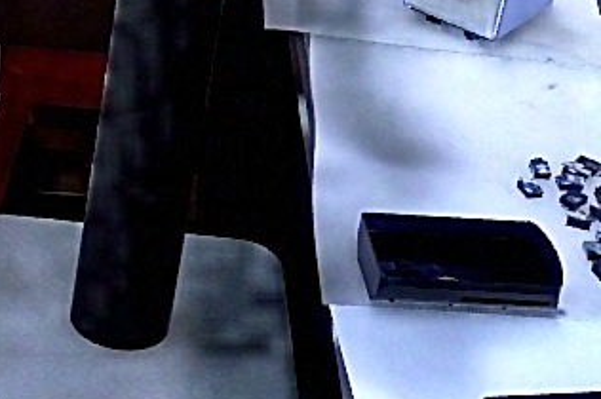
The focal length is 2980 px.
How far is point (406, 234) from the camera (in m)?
3.149
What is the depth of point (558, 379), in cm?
300.3
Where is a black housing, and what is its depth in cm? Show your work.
Position in the image: (485, 249)
Edge pixels: (357, 256), (562, 267)
Size in the image = √((562 - 357)² + (267 - 256)²) = 205 px
Physical size ≈ 21.4 cm
Distance = focal length · physical size / size in the image = 2980 · 21.4 / 205 = 311.1 cm
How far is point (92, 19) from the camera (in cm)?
415.0
